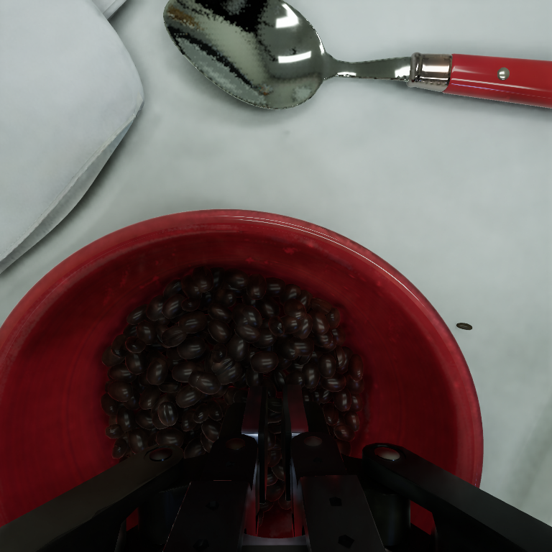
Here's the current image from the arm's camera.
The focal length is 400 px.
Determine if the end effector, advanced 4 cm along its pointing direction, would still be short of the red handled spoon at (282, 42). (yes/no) No
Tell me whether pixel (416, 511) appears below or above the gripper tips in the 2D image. Below
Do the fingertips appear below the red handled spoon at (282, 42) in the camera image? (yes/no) Yes
